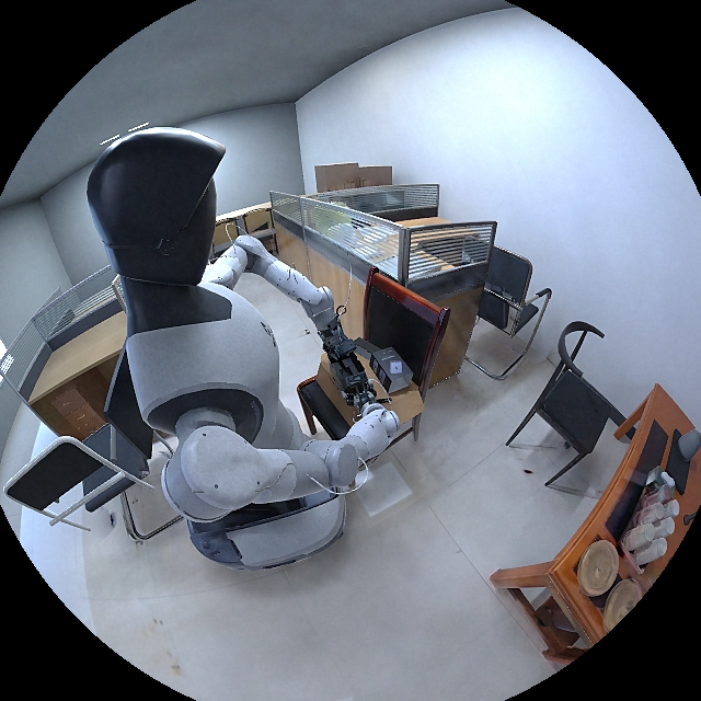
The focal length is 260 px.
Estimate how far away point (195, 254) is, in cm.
29.3
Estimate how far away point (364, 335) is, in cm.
130.4
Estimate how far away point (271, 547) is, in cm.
75.1
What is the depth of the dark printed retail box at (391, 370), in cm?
108.6
